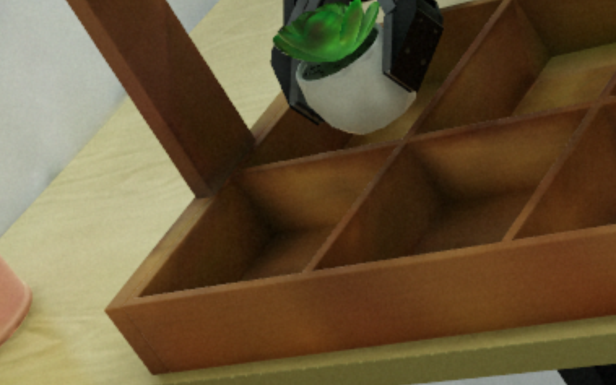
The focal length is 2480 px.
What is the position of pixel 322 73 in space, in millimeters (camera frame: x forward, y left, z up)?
(1389, -8, 66)

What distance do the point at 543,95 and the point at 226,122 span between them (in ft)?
0.601

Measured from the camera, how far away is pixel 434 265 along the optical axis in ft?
3.943

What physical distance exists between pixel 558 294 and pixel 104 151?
613mm

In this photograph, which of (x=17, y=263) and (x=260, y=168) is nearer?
(x=260, y=168)

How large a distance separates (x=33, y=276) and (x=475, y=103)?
0.370 m

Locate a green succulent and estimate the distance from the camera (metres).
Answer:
(364, 101), 1.378 metres

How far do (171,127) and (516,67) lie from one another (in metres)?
0.198

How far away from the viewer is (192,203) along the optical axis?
4.653 ft

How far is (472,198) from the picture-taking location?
4.371ft

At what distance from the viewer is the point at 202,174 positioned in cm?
140.6

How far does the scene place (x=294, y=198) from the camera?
140.5 centimetres

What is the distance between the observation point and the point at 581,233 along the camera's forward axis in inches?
44.92

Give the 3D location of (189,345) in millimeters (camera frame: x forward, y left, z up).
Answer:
(1346, 64, -83)

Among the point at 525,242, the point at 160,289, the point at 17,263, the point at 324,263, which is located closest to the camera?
the point at 525,242

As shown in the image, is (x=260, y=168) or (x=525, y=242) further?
(x=260, y=168)

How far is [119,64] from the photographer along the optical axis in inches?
54.31

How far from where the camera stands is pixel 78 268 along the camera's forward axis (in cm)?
157.2
